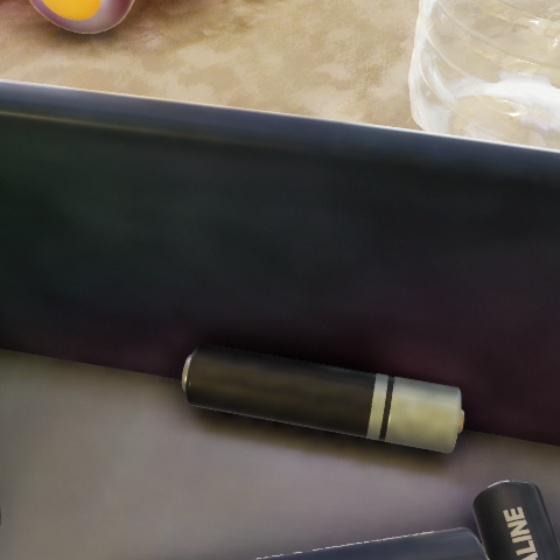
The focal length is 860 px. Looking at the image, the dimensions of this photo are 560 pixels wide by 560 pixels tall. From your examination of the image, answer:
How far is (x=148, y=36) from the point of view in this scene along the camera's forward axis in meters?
0.23

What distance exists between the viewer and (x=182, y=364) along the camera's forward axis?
0.14 m

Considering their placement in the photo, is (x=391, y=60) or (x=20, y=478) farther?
(x=391, y=60)

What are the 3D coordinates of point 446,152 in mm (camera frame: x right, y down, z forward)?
(23, -18, 118)

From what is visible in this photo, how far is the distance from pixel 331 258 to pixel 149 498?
1.80 inches

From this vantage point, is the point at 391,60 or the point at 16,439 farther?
the point at 391,60

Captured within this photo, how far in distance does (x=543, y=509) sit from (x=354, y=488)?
28 mm

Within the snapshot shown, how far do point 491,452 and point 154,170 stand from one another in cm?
6.9

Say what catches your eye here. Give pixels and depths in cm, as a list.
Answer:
- battery [274,384]: 13.4 cm

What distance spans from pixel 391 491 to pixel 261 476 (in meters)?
0.02

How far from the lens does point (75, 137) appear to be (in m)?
0.12

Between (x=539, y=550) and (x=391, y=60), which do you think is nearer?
(x=539, y=550)

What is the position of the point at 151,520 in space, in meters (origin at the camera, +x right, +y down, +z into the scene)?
(-0.019, 0.036, 0.129)

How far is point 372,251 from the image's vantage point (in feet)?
0.41

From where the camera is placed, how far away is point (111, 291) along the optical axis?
139 millimetres

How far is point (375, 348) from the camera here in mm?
136

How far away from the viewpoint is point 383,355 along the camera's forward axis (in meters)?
0.14

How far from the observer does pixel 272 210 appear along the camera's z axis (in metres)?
0.13
